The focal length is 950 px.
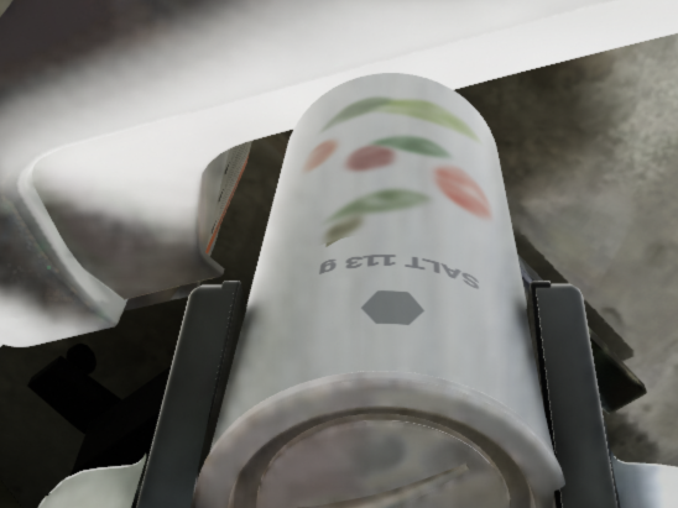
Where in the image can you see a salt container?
[365, 485]

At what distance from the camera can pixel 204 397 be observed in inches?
4.55

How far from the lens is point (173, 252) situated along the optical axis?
0.426 m

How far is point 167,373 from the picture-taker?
135.2cm

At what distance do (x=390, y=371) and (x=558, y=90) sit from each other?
123.4cm

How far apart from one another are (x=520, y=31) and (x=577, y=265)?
117.2cm

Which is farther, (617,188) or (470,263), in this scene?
(617,188)

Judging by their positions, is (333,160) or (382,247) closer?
(382,247)

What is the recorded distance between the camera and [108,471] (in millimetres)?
113

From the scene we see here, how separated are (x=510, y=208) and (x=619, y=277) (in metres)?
0.218

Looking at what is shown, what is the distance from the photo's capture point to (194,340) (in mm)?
122

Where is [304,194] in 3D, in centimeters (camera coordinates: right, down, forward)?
(-0.5, -0.9, 14.1)

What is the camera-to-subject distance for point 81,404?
58.68 inches

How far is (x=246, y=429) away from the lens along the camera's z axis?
10.2 cm

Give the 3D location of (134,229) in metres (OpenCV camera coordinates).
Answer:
(-0.085, -0.011, 0.405)

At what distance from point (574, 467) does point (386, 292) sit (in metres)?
0.029

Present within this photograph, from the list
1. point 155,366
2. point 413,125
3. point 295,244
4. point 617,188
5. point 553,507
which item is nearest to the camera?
point 553,507

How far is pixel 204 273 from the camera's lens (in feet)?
1.468
